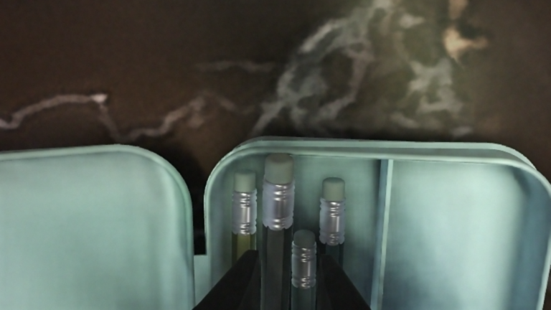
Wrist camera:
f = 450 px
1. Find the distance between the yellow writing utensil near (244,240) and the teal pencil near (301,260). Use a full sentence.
Measured in 3D, the distance from the yellow writing utensil near (244,240) to the teal pencil near (301,260) is 1.8 centimetres.
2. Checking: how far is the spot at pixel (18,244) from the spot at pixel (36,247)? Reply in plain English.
Straight-line distance, the spot at pixel (18,244) to the spot at pixel (36,247): 0.4 centimetres.
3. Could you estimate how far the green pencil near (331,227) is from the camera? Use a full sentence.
From the lens, the green pencil near (331,227) is about 12.8 centimetres away.
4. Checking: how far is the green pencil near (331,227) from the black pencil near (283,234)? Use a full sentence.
The 3D distance between the green pencil near (331,227) and the black pencil near (283,234) comes to 2.0 centimetres.
